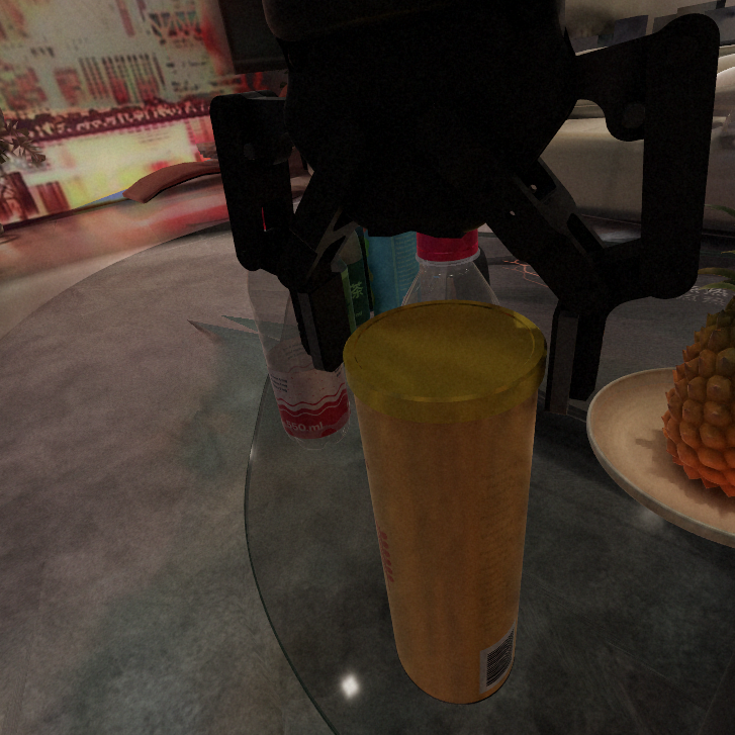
How far is the spot at pixel (x=605, y=388) from where the picture was taken? Use m.
0.407 m.

Find the depth of the yellow chips can near (x=459, y=623). Use m.
0.198 m.

Camera-to-spot at pixel (x=189, y=699) range? Use m.
0.615 m.

Say the depth of the spot at pixel (x=506, y=634). Use m.
0.217 m.

Say the depth of the spot at pixel (x=498, y=491). Use m.
0.160 m.

The spot at pixel (x=433, y=133) and the spot at pixel (x=399, y=293): which one is nearer to the camera?
The spot at pixel (x=433, y=133).

depth from camera for the spot at pixel (x=197, y=434)
Use m.
1.108 m.

